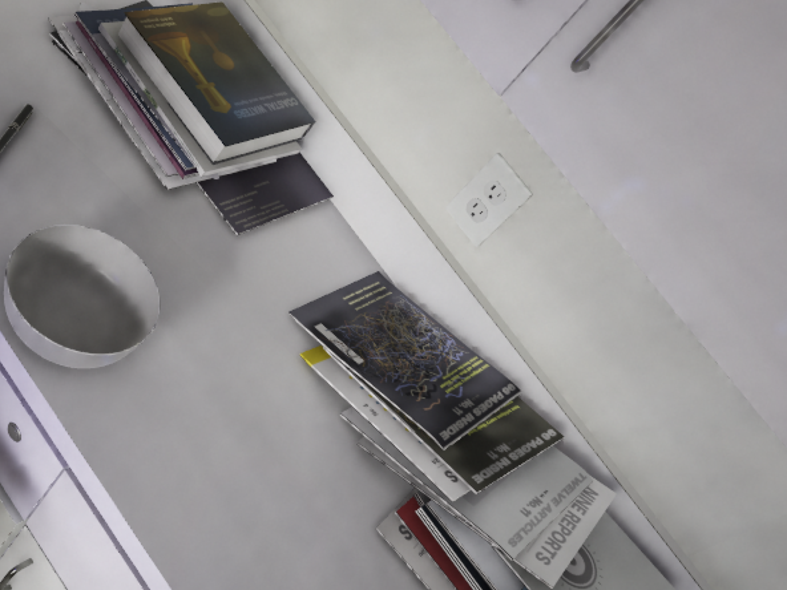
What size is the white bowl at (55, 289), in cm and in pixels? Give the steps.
Real size ≈ 17.4 cm
Edges: (4, 296), (159, 296)
Size in pixels = 159 - 4 = 155 px
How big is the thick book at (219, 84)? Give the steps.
Real size ≈ 24.5 cm
Edges: (162, 8), (268, 148)
Size in pixels = sqrt((268 - 162)^2 + (148 - 8)^2) = 176 px
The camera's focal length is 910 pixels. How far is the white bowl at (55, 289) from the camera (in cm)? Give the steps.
Depth = focal length * real size / size in pixels = 910 * 17.4 / 155 = 102.2 cm
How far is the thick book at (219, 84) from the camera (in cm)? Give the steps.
Depth = focal length * real size / size in pixels = 910 * 24.5 / 176 = 126.7 cm
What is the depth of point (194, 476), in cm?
101.4
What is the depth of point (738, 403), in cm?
109.6
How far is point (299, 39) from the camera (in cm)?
134.6
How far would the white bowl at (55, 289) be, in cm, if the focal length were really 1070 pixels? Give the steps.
Depth = focal length * real size / size in pixels = 1070 * 17.4 / 155 = 120.1 cm
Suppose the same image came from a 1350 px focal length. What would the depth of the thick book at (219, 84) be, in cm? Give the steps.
Depth = focal length * real size / size in pixels = 1350 * 24.5 / 176 = 187.9 cm
